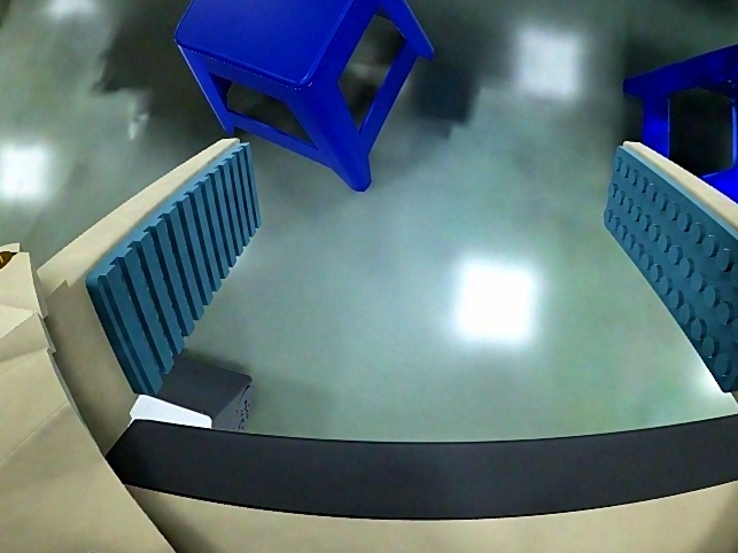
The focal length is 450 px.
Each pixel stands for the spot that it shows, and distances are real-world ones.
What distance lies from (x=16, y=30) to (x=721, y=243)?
1778 mm

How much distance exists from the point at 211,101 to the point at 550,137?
0.740 metres

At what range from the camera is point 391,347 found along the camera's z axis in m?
1.034

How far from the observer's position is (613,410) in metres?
1.007

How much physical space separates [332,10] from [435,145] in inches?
19.66

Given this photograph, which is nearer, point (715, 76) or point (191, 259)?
point (191, 259)

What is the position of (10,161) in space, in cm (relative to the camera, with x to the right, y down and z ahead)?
(-113.0, -34.7, 107.5)

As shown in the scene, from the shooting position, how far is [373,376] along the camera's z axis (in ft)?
3.430

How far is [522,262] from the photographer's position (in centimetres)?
98.8

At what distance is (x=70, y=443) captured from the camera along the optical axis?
0.020m

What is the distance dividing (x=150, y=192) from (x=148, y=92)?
1189mm

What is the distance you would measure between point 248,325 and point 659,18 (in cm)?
133.4

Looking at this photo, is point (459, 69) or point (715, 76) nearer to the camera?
point (715, 76)

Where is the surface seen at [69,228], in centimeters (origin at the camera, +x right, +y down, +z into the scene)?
(-84.6, -12.7, 107.6)

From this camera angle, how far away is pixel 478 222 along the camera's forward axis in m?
0.986

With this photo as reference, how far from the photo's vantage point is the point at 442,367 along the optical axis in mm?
1030

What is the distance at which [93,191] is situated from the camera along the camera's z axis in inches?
41.62

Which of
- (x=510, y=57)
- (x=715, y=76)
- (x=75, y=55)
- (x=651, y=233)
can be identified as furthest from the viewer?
(x=75, y=55)

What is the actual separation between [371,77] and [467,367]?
712mm

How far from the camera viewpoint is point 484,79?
0.948 m

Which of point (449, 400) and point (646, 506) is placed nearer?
point (646, 506)

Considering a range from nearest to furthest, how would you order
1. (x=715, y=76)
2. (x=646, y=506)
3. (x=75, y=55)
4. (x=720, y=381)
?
(x=646, y=506), (x=720, y=381), (x=715, y=76), (x=75, y=55)

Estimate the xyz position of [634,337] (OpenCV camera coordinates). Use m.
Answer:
(0.658, 0.158, 0.983)
